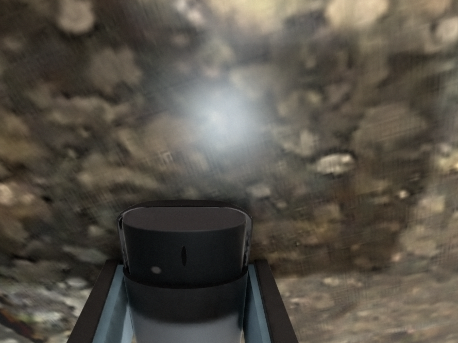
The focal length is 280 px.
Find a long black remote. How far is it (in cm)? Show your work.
Pixel: (174, 255)
Edge pixels: (119, 242), (250, 242)
Size in pixels = 250 - 119 = 131 px
True size ≈ 3.8 cm
Depth = focal length * true size / size in pixels = 280 * 3.8 / 131 = 8.1 cm
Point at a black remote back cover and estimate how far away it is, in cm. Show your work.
Pixel: (208, 325)
Edge pixels: (130, 313), (244, 311)
Size in pixels = sqrt((244 - 130)^2 + (313 - 311)^2) = 114 px
True size ≈ 3.7 cm
Depth = focal length * true size / size in pixels = 280 * 3.7 / 114 = 9.1 cm
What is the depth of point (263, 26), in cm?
6.2
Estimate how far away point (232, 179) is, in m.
0.081
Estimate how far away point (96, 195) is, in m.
0.083
